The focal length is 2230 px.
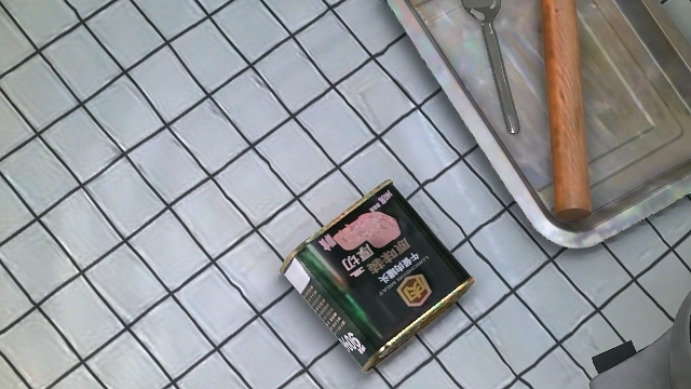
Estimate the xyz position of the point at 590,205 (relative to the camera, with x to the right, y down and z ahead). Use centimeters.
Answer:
(16.8, 0.8, 153.0)

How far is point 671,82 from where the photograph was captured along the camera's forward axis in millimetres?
1604

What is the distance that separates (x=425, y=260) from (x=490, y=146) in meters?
0.12

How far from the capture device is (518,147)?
1557 mm

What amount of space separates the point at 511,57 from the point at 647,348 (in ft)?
1.24

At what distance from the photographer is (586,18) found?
5.272 feet

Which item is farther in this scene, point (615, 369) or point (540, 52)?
point (540, 52)

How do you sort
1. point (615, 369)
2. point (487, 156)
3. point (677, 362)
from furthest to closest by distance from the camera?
point (487, 156) > point (615, 369) > point (677, 362)

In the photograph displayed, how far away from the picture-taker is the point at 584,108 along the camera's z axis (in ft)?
5.18

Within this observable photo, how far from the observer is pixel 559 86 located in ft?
5.10

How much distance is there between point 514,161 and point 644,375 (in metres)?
0.33

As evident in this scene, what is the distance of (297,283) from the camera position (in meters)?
1.46

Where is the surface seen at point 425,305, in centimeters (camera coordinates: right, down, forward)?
(5.2, 7.2, 144.9)

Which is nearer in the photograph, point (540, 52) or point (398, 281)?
point (398, 281)

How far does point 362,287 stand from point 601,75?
0.889ft

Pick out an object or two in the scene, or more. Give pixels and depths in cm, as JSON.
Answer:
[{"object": "grey spoon", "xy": [484, 17], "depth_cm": 158.3}, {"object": "wooden rolling pin", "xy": [552, 18], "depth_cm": 157.6}, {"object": "black meat can", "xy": [404, 268], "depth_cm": 145.5}]

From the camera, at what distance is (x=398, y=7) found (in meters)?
1.56

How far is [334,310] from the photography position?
1443 mm
